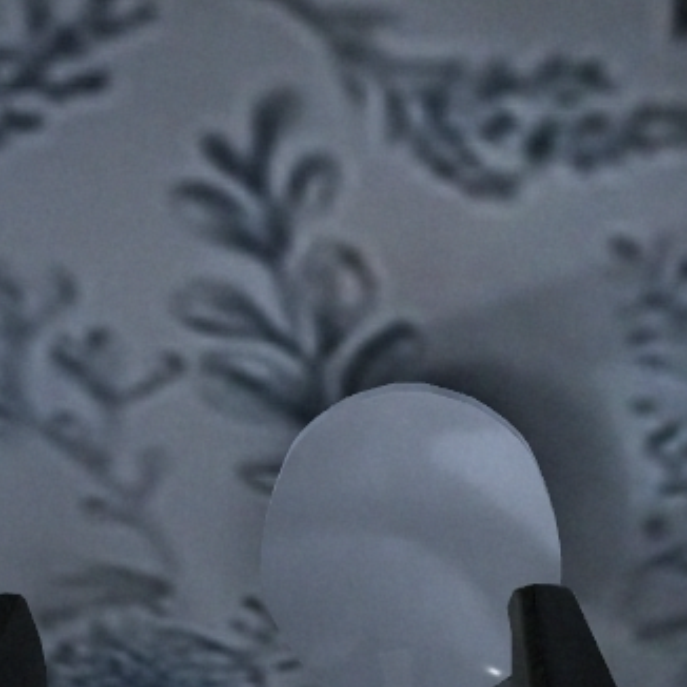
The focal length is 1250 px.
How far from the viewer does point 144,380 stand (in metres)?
0.133

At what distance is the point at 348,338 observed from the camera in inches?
5.05

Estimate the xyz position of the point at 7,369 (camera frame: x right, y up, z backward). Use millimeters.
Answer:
(-35, -3, -133)

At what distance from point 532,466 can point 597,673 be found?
0.031 metres

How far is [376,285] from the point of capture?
0.408ft

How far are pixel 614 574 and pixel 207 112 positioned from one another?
73 mm

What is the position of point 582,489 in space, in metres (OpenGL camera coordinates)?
(0.027, -0.016, -0.139)

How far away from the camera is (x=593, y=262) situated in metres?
0.121

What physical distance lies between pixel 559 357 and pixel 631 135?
26 millimetres

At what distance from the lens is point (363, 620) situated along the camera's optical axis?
0.146 meters

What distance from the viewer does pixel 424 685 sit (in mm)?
148

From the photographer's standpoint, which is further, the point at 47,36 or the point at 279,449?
the point at 279,449

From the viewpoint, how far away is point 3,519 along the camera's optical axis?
0.145m

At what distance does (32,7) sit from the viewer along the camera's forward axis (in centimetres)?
10.9

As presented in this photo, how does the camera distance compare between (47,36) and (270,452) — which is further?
(270,452)

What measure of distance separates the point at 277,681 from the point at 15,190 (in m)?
0.074

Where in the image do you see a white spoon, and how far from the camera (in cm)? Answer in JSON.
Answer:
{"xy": [384, 468], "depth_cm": 13.3}
